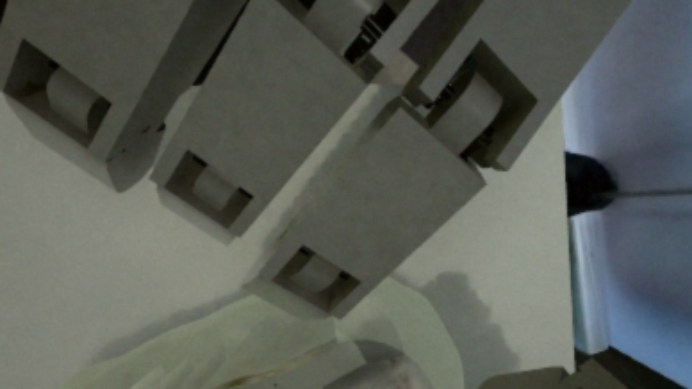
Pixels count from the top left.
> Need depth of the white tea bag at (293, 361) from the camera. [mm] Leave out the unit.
124
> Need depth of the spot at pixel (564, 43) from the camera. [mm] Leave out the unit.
69
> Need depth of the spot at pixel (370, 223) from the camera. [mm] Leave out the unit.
84
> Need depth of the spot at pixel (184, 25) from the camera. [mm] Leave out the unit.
77
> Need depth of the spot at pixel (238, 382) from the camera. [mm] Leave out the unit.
121
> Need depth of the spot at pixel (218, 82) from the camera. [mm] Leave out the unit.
82
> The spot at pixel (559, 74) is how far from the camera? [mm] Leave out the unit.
69
